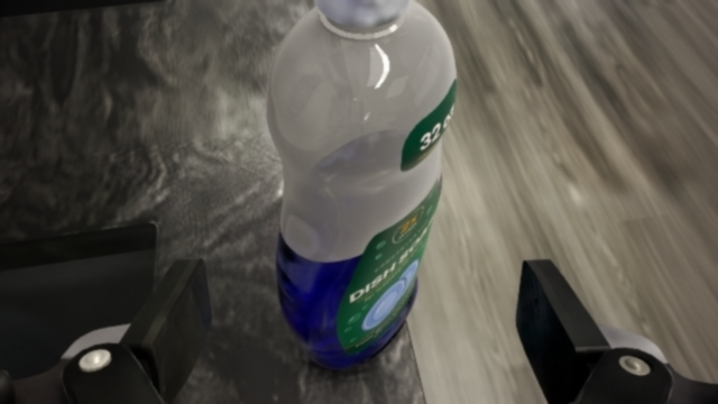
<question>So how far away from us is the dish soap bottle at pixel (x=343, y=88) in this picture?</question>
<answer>14.9 cm.</answer>
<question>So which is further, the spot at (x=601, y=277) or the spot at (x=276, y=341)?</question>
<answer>The spot at (x=601, y=277).</answer>
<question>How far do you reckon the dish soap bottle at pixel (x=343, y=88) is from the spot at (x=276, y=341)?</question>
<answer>24.4 cm.</answer>
